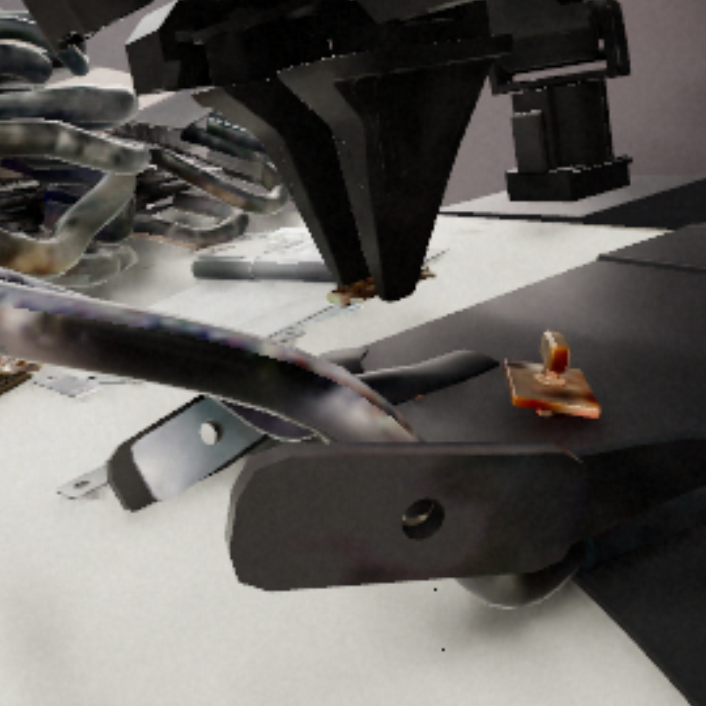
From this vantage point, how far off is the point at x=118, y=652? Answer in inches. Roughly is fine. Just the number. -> 6
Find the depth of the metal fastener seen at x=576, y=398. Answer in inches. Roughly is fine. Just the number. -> 7
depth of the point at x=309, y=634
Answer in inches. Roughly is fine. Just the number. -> 5
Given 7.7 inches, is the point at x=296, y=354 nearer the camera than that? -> yes
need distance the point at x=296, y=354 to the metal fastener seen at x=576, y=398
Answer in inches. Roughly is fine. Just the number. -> 4
